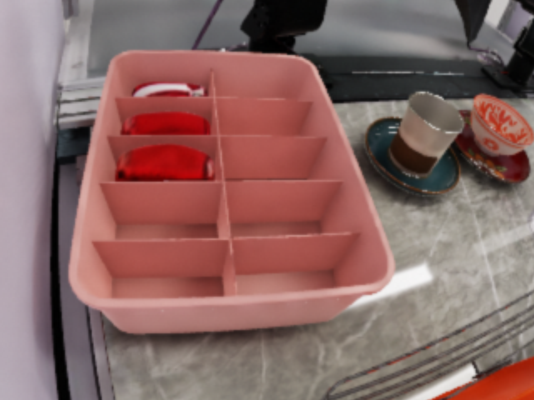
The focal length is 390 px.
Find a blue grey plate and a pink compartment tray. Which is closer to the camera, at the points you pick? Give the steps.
Blue grey plate: pixel (413, 184), depth ~ 45.8 cm
Pink compartment tray: pixel (171, 254), depth ~ 30.9 cm
Comparison: 30.9 < 45.8
Closer to the camera: pink compartment tray
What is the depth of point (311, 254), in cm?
33.9
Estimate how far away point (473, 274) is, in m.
0.387
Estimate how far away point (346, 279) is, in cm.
34.1
